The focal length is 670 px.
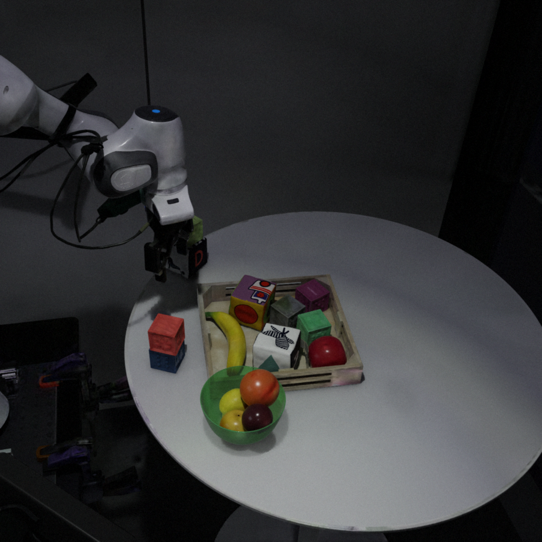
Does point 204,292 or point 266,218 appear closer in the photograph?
point 204,292

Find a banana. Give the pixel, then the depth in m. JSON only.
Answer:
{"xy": [237, 355], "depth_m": 1.333}

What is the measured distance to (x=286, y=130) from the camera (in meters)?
1.98

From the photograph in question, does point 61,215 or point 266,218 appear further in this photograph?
point 61,215

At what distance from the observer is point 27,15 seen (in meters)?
1.61

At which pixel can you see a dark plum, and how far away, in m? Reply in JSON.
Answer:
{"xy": [252, 414], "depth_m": 1.147}

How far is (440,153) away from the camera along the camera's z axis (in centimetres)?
216.7

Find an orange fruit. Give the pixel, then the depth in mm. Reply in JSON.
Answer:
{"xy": [267, 386], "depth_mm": 1185}

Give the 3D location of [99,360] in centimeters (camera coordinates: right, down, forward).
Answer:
(-61.4, 32.1, 240.5)

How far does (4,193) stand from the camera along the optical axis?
1901 mm

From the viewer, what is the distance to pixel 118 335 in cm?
234.7

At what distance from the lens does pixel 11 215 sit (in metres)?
1.95

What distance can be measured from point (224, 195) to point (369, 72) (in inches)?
22.19

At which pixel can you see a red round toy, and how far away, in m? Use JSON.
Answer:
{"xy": [325, 352], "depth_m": 1.303}

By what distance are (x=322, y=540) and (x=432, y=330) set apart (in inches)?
41.70

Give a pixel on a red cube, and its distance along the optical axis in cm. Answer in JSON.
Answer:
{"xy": [165, 326], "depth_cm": 129.0}

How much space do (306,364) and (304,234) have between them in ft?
1.47

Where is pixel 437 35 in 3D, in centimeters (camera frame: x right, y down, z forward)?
(47.1, -66.5, 189.8)

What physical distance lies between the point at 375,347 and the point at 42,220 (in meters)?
1.10

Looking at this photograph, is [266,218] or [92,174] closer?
[92,174]

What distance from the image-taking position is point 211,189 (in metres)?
2.05

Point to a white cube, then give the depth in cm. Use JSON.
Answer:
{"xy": [266, 349], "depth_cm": 128.8}

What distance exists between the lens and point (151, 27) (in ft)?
5.58
